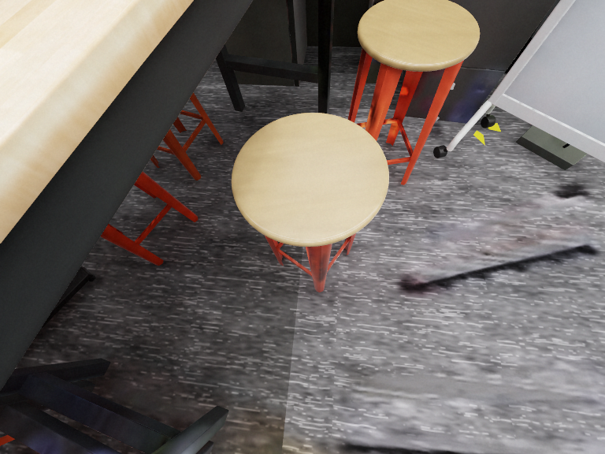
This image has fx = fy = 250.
The stool at (324, 193) is it farther from camera than point (454, 154)? Yes or no? no
Point (182, 404) is how far from the camera? 92.6 centimeters
Please tell me the depth of point (303, 174) as seen from the camera. 51.9 centimeters
Is the camera closer to point (447, 84) than to point (439, 257)? Yes or no? yes
Which of point (191, 278) and point (338, 133) is at the front, depth-wise? point (338, 133)
distance point (439, 257) and the stool at (324, 193) 83.7 centimeters
